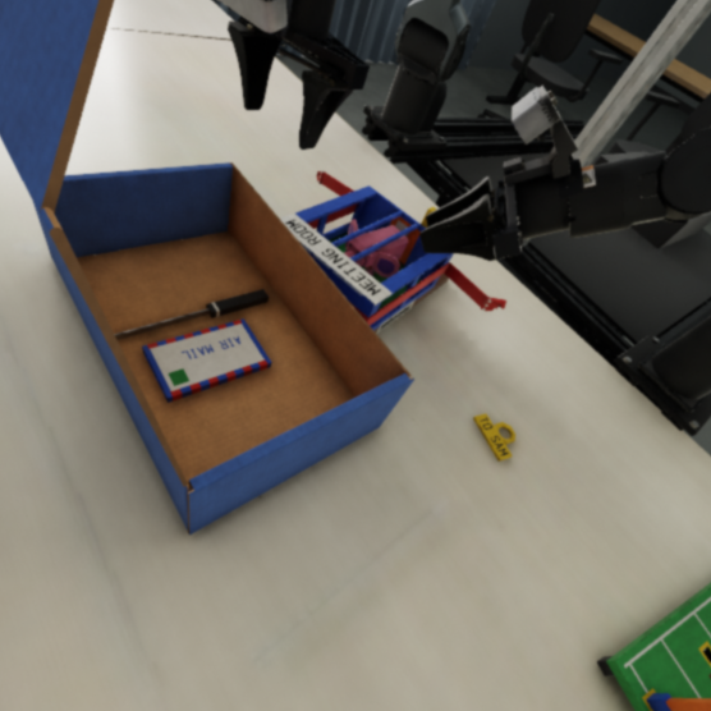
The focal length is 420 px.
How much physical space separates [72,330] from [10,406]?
0.081 meters

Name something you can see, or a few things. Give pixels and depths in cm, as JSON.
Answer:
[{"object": "box", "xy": [325, 356], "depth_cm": 42.1}, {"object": "envelope", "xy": [178, 357], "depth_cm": 36.3}]

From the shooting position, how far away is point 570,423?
476 mm

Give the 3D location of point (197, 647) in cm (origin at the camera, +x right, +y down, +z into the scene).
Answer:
(-9.8, 18.2, 25.3)

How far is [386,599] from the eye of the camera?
11.97 inches

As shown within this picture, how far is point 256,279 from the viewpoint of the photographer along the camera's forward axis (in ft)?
1.517

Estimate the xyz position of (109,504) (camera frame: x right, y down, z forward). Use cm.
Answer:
(-17.2, 10.5, 28.7)

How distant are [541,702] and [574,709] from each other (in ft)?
0.088

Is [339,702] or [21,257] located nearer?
[339,702]

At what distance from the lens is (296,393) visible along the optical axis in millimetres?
387

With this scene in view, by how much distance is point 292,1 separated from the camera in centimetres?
35.7

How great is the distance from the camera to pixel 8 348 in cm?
33.4

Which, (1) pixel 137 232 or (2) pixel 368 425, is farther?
(1) pixel 137 232

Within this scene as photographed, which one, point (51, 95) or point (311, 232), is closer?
point (51, 95)

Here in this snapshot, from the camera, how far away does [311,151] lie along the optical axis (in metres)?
0.682

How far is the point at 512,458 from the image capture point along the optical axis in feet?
1.378

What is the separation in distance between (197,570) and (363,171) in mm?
619

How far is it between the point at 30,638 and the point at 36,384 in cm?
17.8
